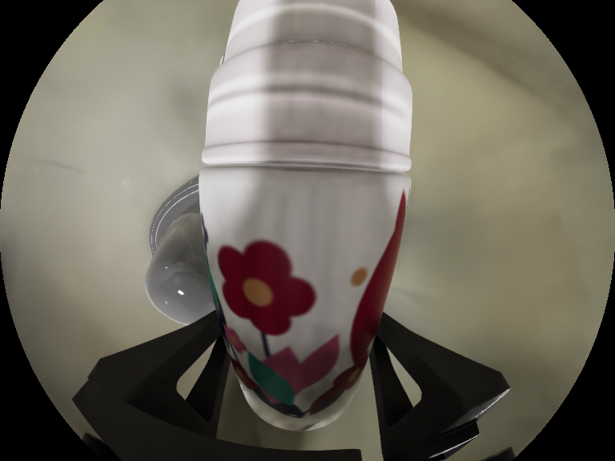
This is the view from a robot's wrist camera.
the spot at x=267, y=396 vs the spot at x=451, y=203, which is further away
the spot at x=451, y=203
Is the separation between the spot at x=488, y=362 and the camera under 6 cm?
no
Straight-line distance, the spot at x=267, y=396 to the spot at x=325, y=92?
9.8 cm
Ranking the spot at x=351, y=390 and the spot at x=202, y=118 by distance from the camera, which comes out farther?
the spot at x=202, y=118
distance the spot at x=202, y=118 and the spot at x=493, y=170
19.6 cm
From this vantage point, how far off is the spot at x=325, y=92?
3.4 cm
